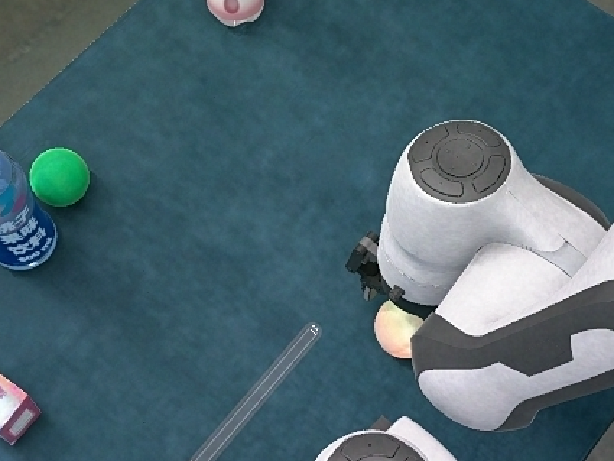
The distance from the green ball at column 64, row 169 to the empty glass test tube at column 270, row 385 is 311 mm.
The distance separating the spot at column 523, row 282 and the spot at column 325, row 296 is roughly 397 mm.
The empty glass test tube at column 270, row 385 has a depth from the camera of 1007 mm.
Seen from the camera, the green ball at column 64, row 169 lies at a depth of 1058 mm.
